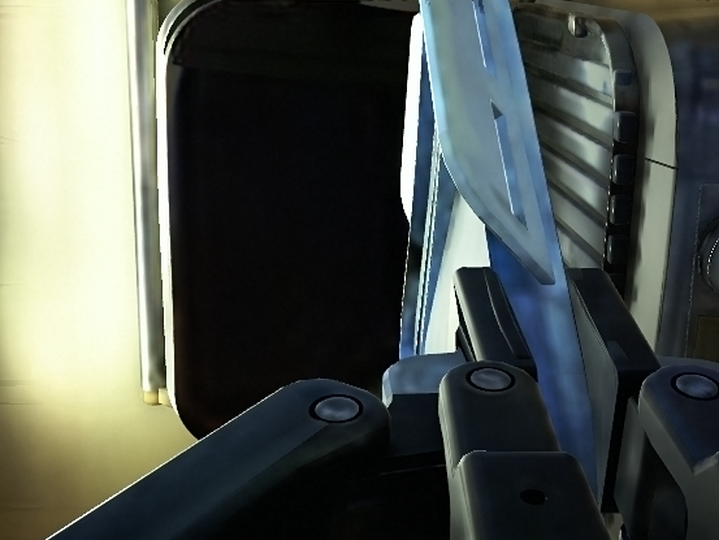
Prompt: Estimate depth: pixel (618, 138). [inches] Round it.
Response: 17 in

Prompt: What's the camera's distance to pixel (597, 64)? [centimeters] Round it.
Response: 46 cm

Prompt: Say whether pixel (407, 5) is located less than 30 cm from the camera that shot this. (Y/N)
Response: N

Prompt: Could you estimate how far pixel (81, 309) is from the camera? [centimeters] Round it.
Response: 82 cm

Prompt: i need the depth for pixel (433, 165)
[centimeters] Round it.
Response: 30 cm

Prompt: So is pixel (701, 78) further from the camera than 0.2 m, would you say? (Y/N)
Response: Y

